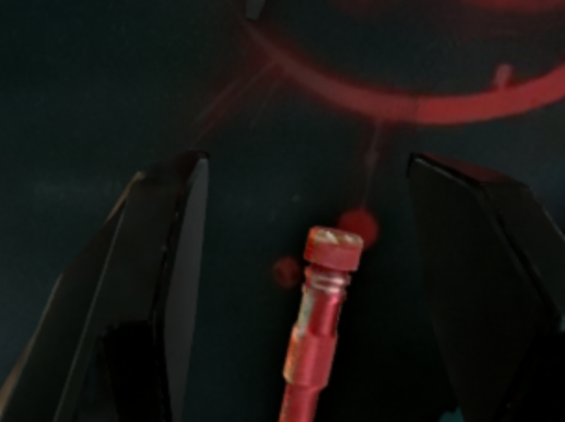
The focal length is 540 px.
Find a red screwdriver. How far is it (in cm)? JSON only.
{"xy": [304, 380], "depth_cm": 15.4}
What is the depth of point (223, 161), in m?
0.164
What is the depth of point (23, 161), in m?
0.168
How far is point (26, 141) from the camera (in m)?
0.167
